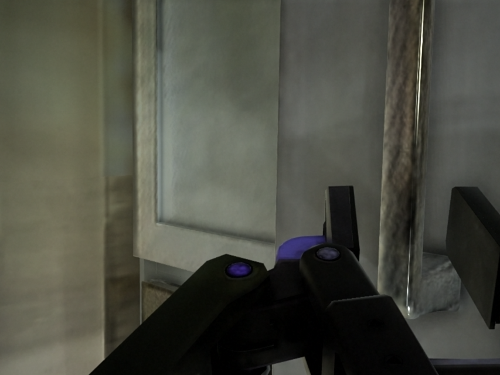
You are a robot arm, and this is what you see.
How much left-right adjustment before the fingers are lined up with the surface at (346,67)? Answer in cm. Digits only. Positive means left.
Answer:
1.0
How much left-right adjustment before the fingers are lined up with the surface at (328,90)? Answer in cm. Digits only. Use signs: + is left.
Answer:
1.7
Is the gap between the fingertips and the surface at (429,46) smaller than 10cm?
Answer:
yes
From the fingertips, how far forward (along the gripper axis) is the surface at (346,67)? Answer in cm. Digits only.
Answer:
7.3
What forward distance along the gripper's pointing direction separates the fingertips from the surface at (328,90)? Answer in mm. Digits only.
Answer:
75
